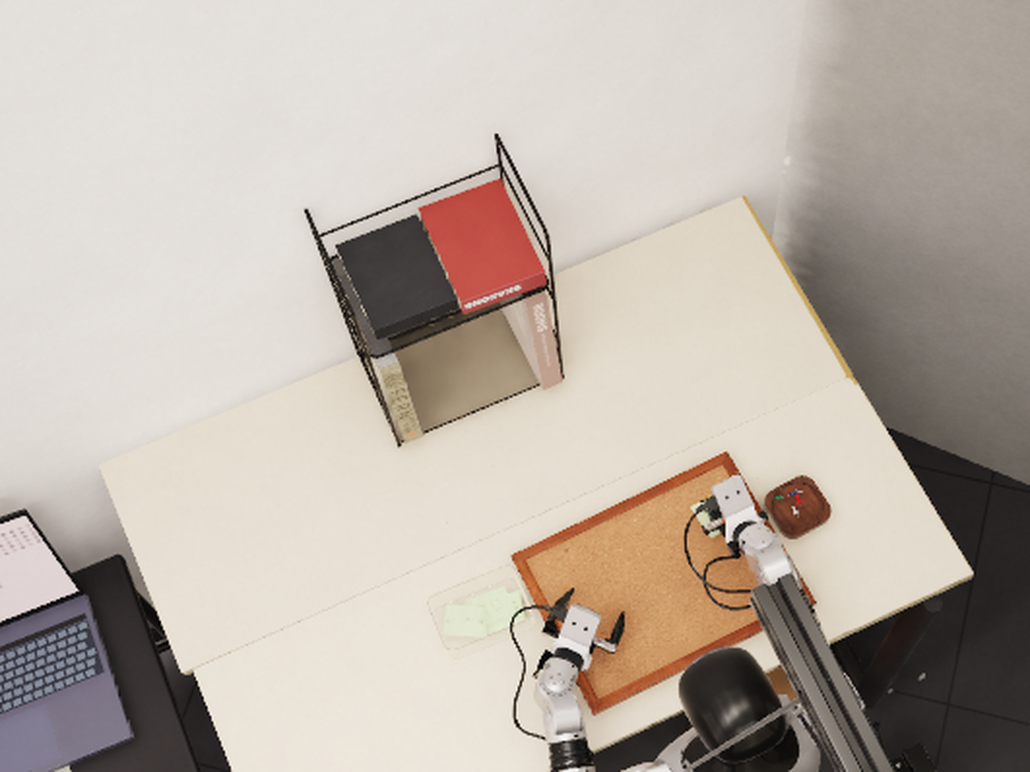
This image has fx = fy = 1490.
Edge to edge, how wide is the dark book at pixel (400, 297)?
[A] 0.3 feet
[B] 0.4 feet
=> [B]
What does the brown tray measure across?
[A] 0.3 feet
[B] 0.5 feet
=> [A]
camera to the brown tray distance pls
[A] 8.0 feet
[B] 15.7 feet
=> [A]
